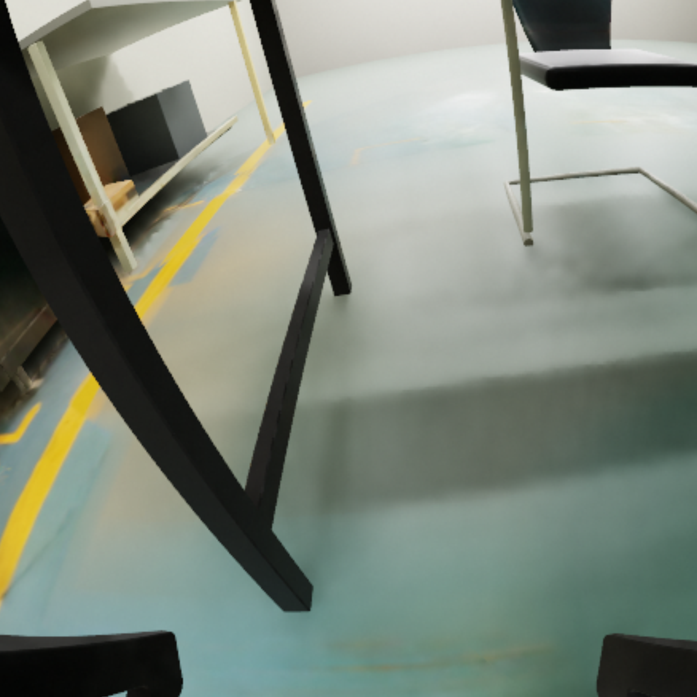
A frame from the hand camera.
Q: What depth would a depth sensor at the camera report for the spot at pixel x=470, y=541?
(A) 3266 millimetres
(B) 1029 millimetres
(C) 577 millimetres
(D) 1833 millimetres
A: (C) 577 millimetres
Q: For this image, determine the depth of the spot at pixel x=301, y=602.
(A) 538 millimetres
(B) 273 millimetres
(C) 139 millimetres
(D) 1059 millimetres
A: (A) 538 millimetres
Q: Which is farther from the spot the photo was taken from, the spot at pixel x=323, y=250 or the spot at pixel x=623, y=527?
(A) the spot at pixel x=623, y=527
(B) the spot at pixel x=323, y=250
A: (B) the spot at pixel x=323, y=250
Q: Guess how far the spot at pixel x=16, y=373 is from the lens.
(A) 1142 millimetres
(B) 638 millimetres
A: (A) 1142 millimetres
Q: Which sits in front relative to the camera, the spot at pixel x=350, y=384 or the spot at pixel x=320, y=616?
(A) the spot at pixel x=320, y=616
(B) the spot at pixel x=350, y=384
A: (A) the spot at pixel x=320, y=616
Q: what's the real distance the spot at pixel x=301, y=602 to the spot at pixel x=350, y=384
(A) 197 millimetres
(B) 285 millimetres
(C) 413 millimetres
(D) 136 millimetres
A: (C) 413 millimetres
